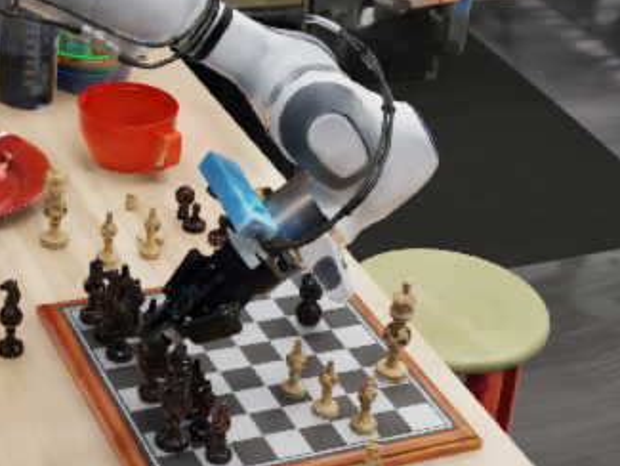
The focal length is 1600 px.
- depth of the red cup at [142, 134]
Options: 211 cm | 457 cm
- 211 cm
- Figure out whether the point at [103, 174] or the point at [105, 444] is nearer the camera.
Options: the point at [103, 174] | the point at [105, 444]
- the point at [105, 444]
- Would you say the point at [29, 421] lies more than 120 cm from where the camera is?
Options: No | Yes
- Yes
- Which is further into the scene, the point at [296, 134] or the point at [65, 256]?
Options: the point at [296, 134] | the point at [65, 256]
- the point at [65, 256]
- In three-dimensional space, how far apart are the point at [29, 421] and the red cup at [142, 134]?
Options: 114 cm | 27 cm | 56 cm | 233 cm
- 56 cm
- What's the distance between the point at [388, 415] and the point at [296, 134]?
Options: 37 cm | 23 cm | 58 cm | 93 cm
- 37 cm
